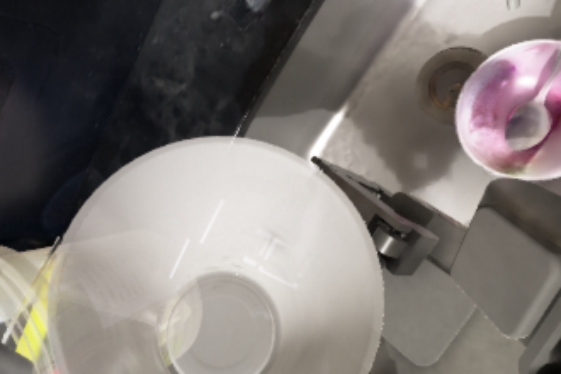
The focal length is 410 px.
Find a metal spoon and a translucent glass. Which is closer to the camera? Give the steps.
Metal spoon: at (526, 118), depth ≈ 41.1 cm
Translucent glass: at (233, 249), depth ≈ 17.6 cm
Depths: 17.6 < 41.1
Closer to the camera: translucent glass
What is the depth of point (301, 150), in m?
0.53
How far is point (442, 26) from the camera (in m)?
0.45
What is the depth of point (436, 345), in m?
0.21
